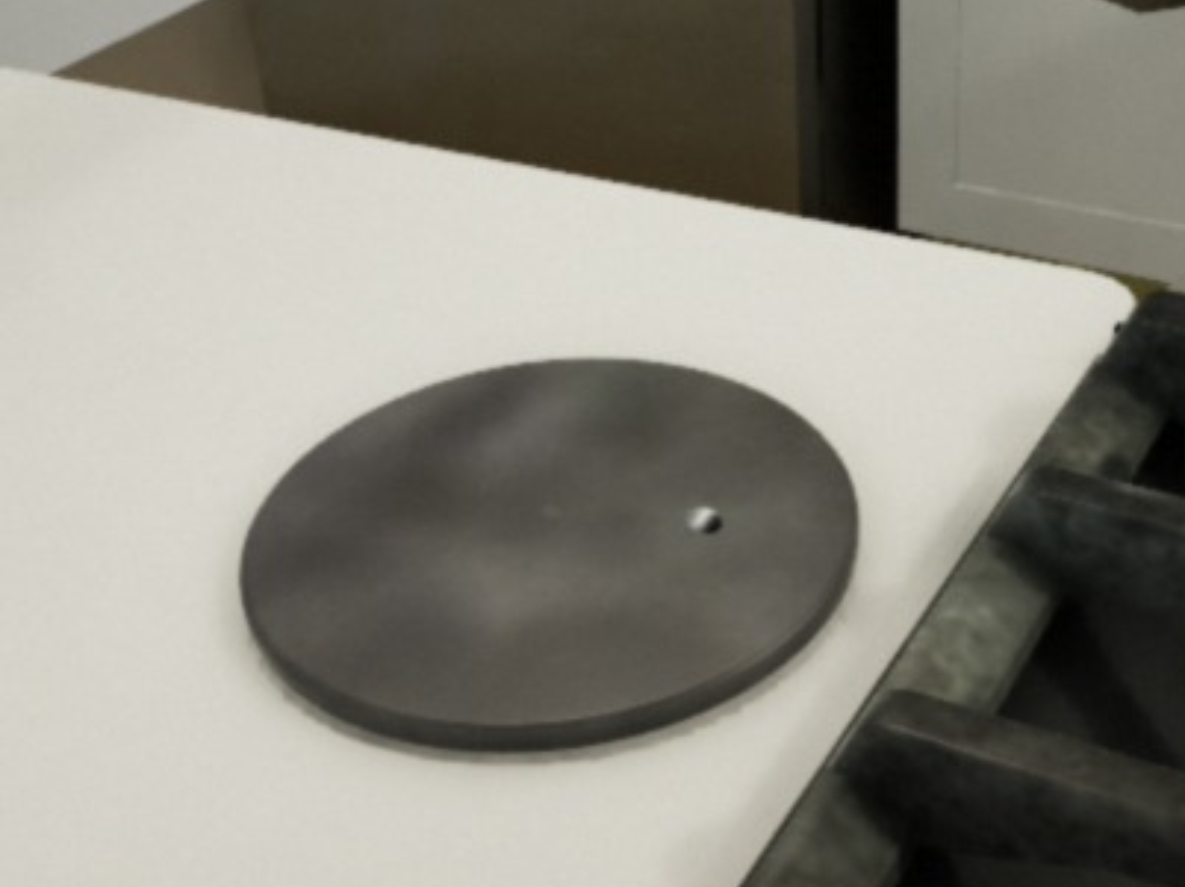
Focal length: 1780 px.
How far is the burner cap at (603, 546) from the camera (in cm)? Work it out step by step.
Actual span: about 10.8 cm
Edges: (242, 606), (857, 504)
Span in the image = sqrt((857 - 242)^2 + (606 - 504)^2) = 623 px
Depth = focal length * actual span / span in the image = 1780 * 10.8 / 623 = 30.9 cm
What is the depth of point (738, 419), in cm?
34.3
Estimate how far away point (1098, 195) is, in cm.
196.3
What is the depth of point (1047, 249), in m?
2.018
